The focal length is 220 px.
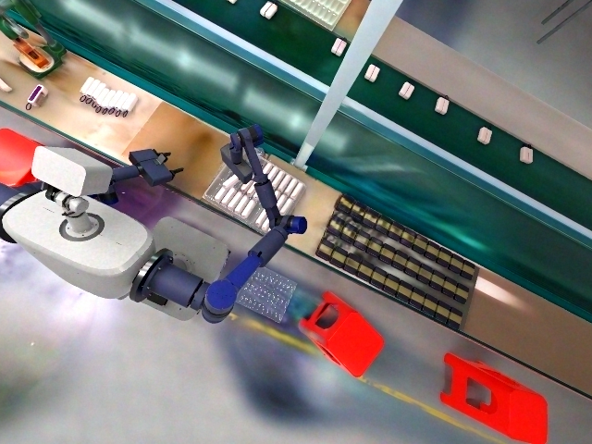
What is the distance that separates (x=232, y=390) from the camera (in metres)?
1.723

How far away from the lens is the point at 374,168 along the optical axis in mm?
1430

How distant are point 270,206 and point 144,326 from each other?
63.63 inches

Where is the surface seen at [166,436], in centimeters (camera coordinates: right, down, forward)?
(-95.2, 156.0, 157.1)

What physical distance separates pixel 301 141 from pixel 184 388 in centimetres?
197.5

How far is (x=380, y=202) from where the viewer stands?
1396mm

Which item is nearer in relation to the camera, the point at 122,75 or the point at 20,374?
the point at 122,75

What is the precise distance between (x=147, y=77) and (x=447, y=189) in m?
1.935

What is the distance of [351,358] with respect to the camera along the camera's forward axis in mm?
1489

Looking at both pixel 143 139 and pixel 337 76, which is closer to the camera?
pixel 337 76

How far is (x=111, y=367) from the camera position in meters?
1.565

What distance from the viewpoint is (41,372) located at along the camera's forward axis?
4.803ft

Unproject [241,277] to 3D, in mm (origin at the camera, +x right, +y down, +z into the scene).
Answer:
(-162, 165, 652)

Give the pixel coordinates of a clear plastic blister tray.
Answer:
(255,212)

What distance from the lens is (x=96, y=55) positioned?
45.74 inches

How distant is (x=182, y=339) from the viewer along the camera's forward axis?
170.6 centimetres

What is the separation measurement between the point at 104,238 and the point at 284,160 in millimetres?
948

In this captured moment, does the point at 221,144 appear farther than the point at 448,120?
No
